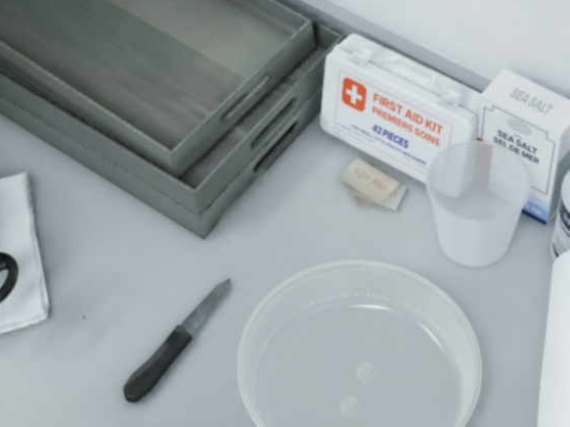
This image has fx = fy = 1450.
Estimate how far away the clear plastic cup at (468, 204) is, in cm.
166.2
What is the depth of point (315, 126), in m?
1.808
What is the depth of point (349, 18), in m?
1.781
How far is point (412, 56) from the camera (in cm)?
173.3
